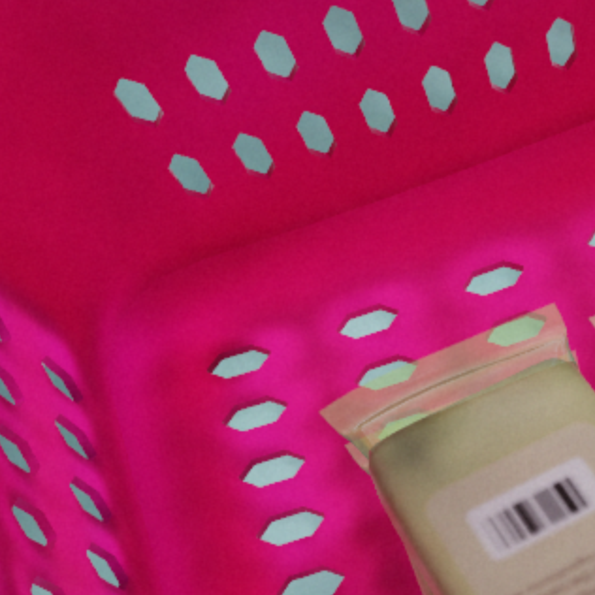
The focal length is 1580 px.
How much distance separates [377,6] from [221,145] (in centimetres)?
3.9

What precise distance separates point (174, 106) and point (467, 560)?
0.100 meters

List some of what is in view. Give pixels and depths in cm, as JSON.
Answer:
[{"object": "packet", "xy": [488, 458], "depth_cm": 23.3}]

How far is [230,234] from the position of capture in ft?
1.014

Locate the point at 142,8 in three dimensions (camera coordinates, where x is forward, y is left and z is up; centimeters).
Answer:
(25.8, 2.5, 4.7)

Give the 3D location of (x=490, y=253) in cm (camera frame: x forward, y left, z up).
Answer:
(30.2, -3.7, 0.8)

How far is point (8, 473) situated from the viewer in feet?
0.784

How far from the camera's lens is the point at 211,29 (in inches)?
10.48

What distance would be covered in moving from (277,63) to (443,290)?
68 mm

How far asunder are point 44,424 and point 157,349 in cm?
4.6

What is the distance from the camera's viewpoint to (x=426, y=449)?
0.235m

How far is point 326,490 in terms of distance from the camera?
0.285m

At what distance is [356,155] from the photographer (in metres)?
0.300

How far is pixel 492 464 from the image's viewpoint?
0.232 m

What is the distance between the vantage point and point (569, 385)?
237 mm
